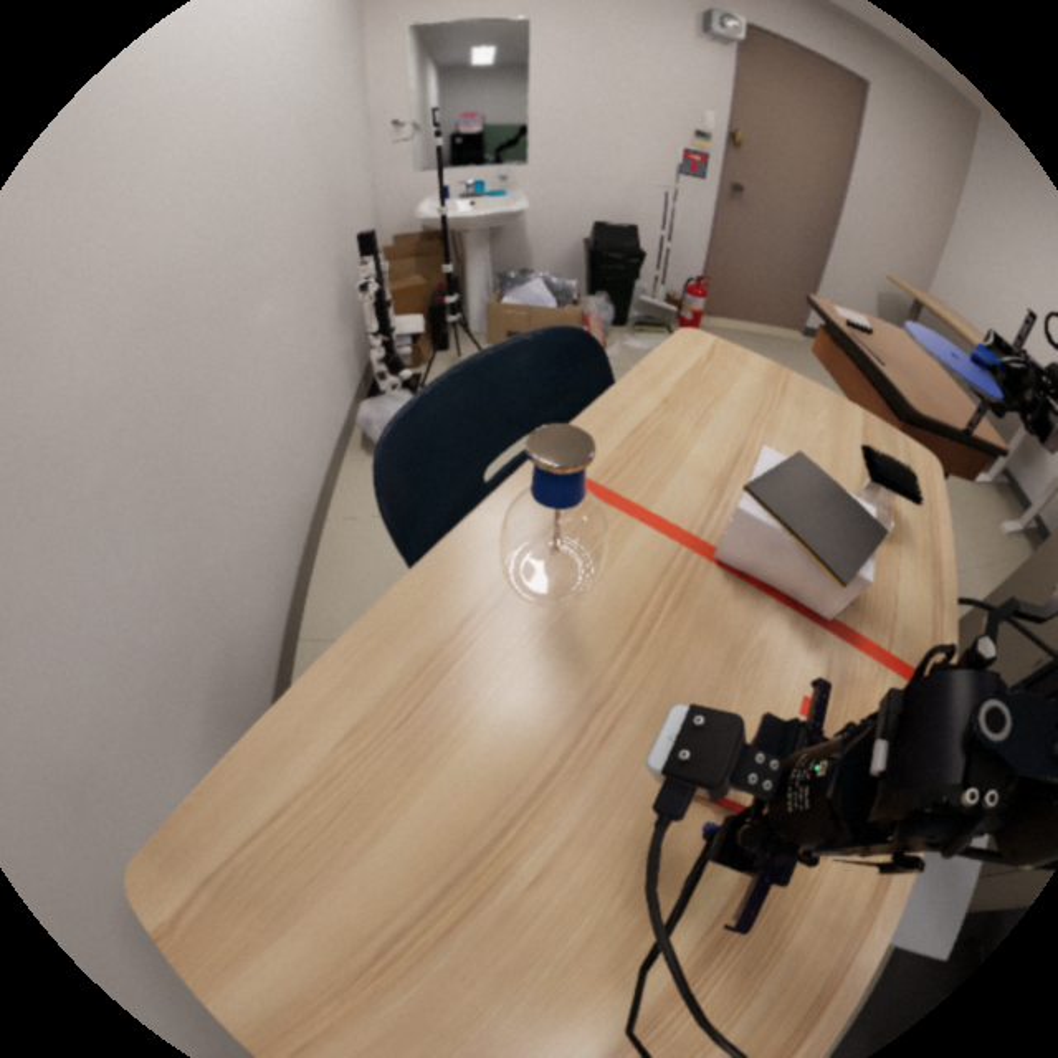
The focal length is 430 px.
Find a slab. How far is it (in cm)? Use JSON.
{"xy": [843, 552], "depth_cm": 32.4}
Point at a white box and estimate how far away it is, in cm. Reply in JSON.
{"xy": [791, 567], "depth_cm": 36.7}
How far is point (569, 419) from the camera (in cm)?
65.8
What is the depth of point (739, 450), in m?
0.53
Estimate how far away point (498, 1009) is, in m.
0.17
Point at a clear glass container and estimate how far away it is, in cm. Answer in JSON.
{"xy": [533, 551], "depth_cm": 32.7}
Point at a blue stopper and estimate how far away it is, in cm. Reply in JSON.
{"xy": [564, 486], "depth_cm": 29.7}
